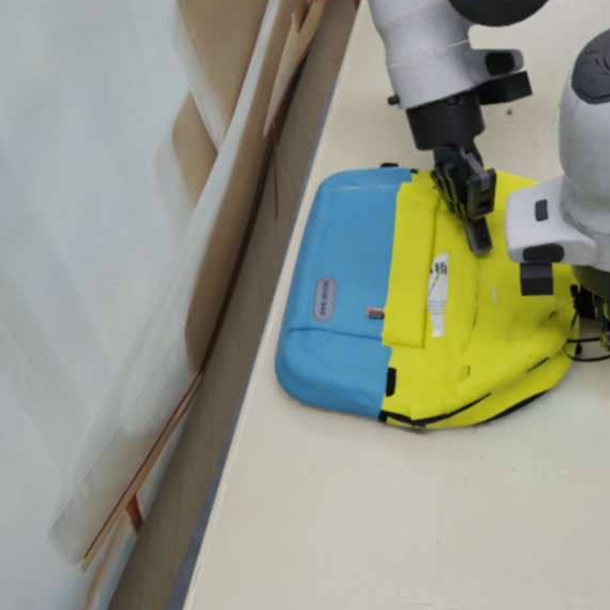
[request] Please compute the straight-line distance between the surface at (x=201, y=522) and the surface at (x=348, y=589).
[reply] ~888 mm
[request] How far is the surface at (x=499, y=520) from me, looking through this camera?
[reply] ~674 mm
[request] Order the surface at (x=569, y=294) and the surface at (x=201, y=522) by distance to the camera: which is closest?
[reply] the surface at (x=569, y=294)
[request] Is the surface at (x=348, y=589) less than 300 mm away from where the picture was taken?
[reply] no
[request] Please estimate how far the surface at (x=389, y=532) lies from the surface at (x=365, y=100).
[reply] ~644 mm
